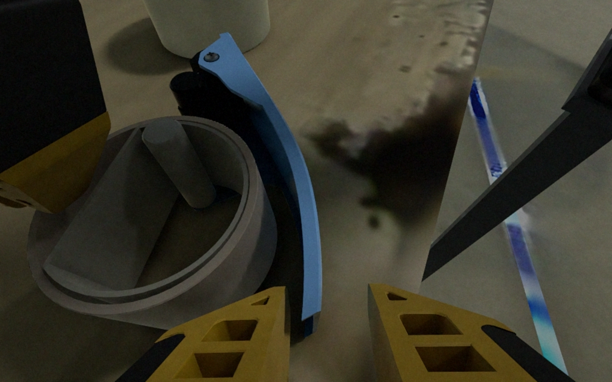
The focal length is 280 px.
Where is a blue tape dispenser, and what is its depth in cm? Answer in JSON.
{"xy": [121, 249], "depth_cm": 11.7}
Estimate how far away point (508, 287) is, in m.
0.847
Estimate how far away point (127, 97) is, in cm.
21.0
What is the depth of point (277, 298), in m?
0.078
